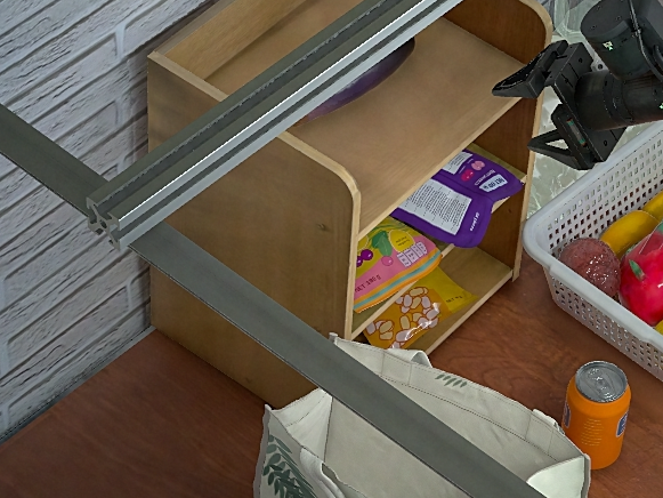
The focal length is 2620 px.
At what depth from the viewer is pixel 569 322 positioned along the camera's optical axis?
2890 mm

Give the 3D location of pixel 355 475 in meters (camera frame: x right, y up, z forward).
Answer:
(0.024, -0.231, 2.681)

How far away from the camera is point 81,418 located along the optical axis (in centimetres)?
277.8

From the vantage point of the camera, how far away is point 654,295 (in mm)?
2824

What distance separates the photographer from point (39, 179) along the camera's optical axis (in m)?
1.736

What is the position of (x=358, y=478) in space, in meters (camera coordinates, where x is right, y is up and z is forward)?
(0.028, -0.233, 2.681)

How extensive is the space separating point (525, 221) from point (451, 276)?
107 mm

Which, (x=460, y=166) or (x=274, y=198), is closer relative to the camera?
(x=274, y=198)

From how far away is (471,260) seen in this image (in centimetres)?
291.9

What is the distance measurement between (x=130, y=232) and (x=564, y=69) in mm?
860

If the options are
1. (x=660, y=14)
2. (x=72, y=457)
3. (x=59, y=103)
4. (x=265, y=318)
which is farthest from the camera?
(x=72, y=457)

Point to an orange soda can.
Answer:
(584, 407)

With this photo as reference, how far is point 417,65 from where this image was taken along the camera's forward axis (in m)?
2.690

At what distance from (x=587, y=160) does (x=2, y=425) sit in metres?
0.705

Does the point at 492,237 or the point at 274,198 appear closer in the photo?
the point at 274,198

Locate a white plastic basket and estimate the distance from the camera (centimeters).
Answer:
(535, 245), 282.0 centimeters

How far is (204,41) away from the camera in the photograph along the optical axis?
2623 mm

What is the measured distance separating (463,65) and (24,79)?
0.477 meters

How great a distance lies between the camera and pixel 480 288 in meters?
2.892
